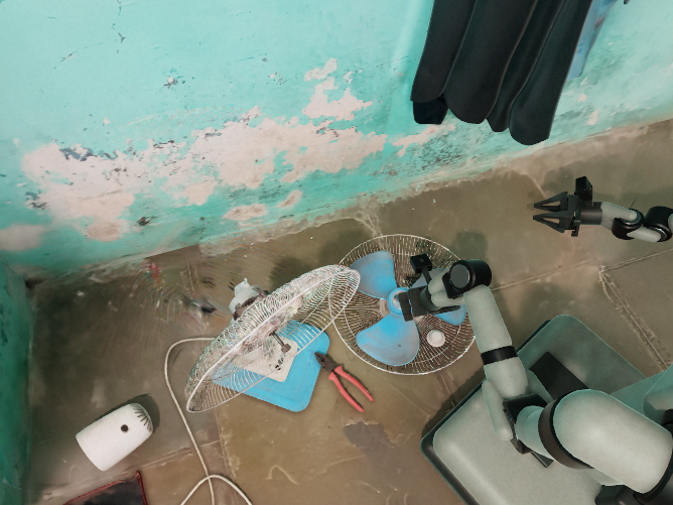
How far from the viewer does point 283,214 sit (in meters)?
1.423

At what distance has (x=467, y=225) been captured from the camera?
1.448 m

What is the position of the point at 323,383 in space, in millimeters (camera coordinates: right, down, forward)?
(-34, 343, 1194)

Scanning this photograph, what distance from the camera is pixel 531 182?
5.040 feet

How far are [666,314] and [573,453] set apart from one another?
1014mm

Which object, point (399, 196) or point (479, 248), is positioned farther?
point (399, 196)

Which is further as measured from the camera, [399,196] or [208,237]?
[399,196]

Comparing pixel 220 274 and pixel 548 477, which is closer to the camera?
pixel 548 477

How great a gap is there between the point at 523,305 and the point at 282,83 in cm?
89.1

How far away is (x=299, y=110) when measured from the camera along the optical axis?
1.088 metres

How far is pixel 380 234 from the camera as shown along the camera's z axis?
1427mm

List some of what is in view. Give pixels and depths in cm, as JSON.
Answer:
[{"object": "white back wire guard", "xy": [247, 342], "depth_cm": 90.7}, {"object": "white tapered cylinder", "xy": [129, 424], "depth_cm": 104.6}, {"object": "blue fan blade", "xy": [396, 345], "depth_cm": 122.0}, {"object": "red handled pliers", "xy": [329, 365], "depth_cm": 118.9}]

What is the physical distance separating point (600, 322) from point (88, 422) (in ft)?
4.570

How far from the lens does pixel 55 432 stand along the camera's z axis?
1.120 meters

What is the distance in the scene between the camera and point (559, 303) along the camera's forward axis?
1320mm

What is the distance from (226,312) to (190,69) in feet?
2.167

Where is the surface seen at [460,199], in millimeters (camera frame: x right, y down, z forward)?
(404, -174, 1499)

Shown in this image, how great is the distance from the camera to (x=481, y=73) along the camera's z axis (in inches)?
36.06
